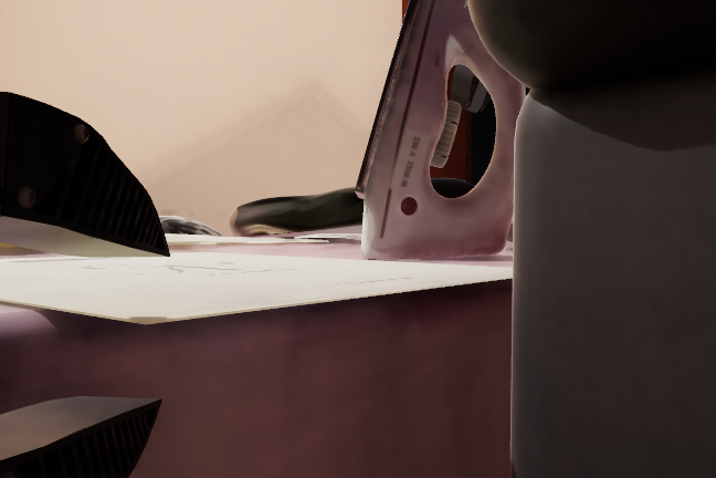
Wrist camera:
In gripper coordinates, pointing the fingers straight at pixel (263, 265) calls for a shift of 3.8 cm left and 2.8 cm up.
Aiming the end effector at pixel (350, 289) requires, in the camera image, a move up.
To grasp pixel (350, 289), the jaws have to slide right.
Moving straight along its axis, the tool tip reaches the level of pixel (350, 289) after 8.4 cm.
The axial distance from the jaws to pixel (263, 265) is 21.3 cm.
